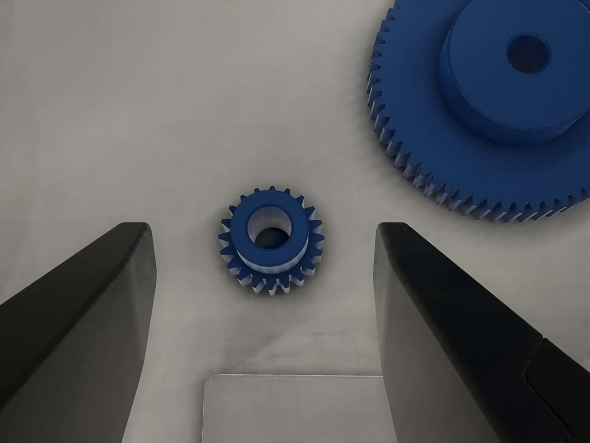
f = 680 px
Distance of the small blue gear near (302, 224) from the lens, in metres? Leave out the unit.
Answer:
0.132
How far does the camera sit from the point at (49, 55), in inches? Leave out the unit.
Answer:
6.4
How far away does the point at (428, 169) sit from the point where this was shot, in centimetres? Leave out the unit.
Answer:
14.5
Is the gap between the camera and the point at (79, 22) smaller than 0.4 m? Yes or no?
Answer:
Yes.
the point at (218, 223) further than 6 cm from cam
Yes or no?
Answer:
Yes.
